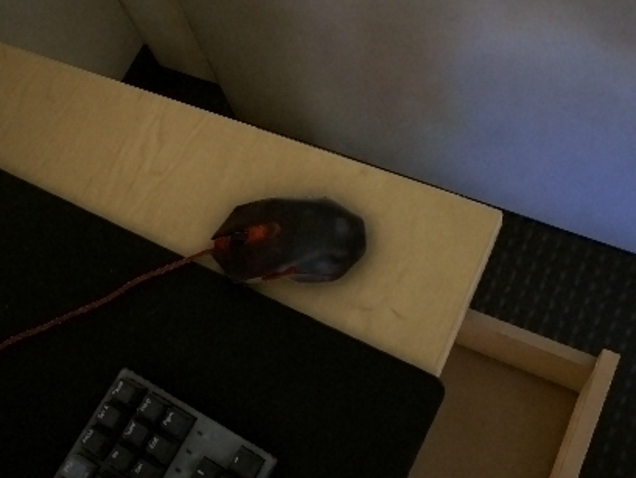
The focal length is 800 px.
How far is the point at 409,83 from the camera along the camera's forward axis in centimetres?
116.5

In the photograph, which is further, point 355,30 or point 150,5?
point 150,5

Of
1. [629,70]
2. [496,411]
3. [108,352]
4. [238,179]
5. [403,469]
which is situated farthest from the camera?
[629,70]

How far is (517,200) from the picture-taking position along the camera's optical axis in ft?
4.441

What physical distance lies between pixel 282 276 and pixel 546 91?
0.585 m

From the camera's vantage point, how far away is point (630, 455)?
123.4 cm

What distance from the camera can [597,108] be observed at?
3.337 feet

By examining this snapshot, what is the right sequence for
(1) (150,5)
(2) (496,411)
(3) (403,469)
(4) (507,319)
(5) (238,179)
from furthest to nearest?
1. (1) (150,5)
2. (4) (507,319)
3. (2) (496,411)
4. (5) (238,179)
5. (3) (403,469)

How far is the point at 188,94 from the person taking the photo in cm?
163.7

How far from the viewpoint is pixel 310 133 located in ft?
4.868

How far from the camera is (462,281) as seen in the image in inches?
23.38

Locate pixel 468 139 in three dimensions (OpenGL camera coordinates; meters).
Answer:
(0.234, 0.154, -1.238)

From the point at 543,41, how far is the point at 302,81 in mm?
469

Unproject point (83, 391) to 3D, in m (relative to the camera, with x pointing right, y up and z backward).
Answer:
(-0.180, -0.117, -0.609)

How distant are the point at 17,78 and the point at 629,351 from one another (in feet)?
3.318

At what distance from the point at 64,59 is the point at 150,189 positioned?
2.733ft

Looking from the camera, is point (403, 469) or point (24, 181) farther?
point (24, 181)

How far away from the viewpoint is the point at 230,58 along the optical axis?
1350 millimetres

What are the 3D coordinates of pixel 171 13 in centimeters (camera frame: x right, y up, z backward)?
(-26.4, 40.7, -142.8)

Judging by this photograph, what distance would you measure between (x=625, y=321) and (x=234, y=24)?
0.792 meters

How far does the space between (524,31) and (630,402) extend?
0.642m

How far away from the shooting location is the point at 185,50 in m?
1.542

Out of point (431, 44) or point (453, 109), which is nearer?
point (431, 44)
